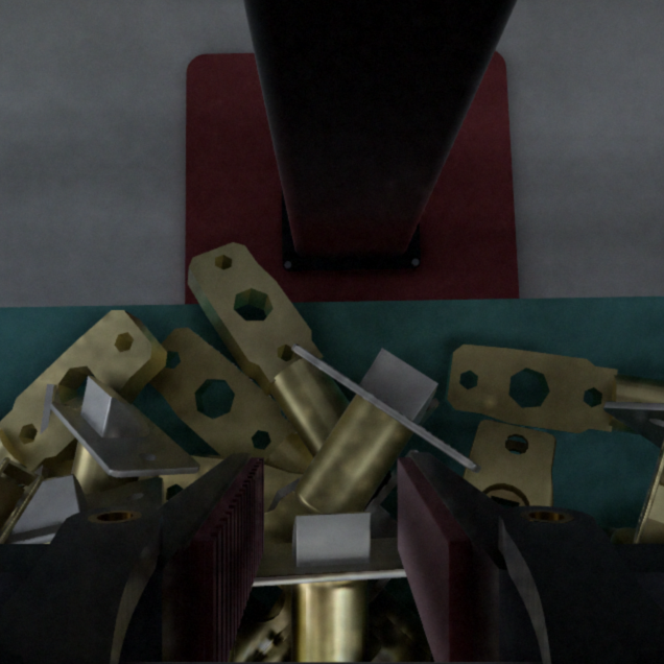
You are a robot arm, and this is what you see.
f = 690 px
Question: which is deeper the spot at pixel (232, 158) or the spot at pixel (218, 592)
Answer: The spot at pixel (232, 158).

Question: the spot at pixel (440, 203) vs the spot at pixel (456, 558), which is further away
Answer: The spot at pixel (440, 203).

Question: For this image, determine the depth of the spot at pixel (264, 112). I need it in m.
Answer: ~0.997m.

Question: How far does the camera sit from the spot at pixel (568, 364) in m?
Answer: ~0.224m.

Question: For this image, determine the depth of the spot at pixel (596, 417). I need it in m.
Answer: ~0.221m.

